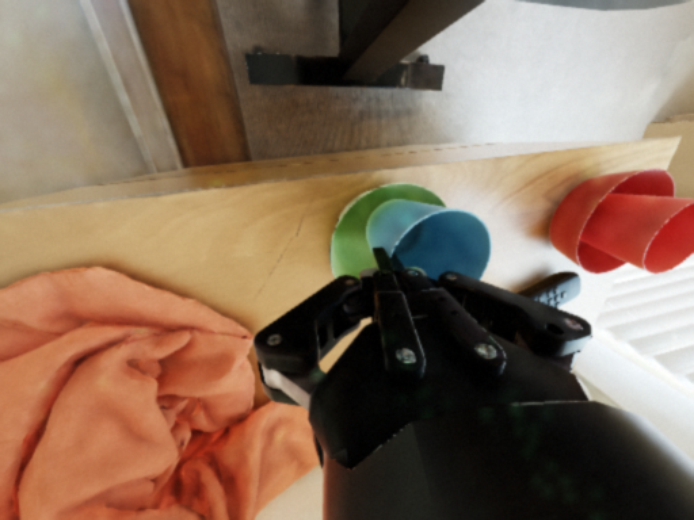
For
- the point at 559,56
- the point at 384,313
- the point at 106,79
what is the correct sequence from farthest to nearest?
1. the point at 559,56
2. the point at 106,79
3. the point at 384,313

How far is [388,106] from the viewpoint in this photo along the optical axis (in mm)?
892

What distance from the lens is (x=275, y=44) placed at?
75.5 centimetres

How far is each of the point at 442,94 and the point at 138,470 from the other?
47.18 inches

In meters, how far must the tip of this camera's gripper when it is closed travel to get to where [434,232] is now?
0.08

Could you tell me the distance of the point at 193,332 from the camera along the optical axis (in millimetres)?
242

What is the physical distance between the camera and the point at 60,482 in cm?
16.9

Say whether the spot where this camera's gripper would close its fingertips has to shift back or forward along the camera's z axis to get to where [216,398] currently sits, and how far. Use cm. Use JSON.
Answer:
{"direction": "forward", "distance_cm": 9.9}

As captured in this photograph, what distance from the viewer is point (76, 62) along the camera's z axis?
1.621ft

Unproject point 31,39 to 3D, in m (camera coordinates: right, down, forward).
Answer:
(-0.536, -0.375, 0.410)

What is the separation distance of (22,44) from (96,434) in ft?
2.06

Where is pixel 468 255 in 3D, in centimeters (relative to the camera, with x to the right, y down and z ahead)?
(9.4, -0.4, 18.6)

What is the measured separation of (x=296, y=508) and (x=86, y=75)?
940mm

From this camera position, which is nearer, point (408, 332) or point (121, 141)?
point (408, 332)

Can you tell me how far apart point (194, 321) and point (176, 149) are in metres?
0.83

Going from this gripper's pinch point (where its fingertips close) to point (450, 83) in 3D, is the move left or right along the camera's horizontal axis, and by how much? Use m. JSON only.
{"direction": "right", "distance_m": 0.364}

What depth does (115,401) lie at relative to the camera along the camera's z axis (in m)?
0.19

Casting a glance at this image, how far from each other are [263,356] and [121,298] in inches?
8.65

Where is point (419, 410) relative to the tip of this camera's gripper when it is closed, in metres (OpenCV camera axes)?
(-0.005, 0.040, -0.108)

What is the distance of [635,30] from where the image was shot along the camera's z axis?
0.96 m

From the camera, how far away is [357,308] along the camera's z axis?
124 millimetres

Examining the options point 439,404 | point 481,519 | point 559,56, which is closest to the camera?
point 481,519

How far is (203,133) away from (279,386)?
3.228 feet

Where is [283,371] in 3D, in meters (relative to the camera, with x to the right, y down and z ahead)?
(-0.022, 0.038, 0.083)

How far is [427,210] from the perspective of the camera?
5.98 inches

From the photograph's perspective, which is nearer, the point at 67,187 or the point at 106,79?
the point at 67,187
